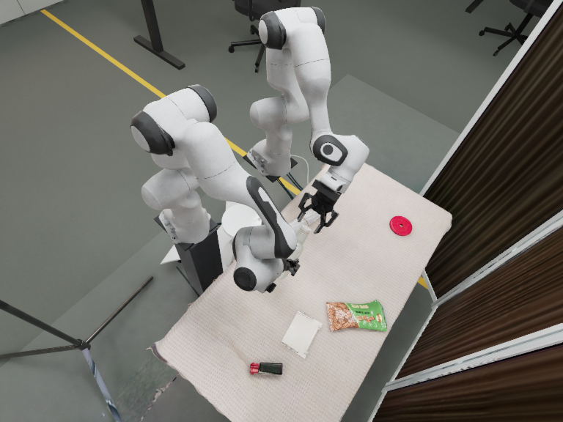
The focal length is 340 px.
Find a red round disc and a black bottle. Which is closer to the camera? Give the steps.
Red round disc: at (397, 220), depth ≈ 151.3 cm
Black bottle: at (262, 371), depth ≈ 112.1 cm
Comparison: 112.1 < 151.3
Closer: black bottle
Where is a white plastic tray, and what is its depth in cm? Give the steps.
Pixel: (300, 341)
Endpoints: (292, 351), (311, 317)
Apparent size = √((311 - 292)² + (351 - 317)²) = 39 px
Actual size ≈ 13.4 cm
Distance = focal length × actual size / apparent size = 340 × 13.4 / 39 = 116.8 cm
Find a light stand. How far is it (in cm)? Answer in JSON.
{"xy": [24, 316], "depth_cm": 117.3}
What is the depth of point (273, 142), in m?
1.434
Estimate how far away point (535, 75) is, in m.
1.229
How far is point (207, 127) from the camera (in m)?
0.778
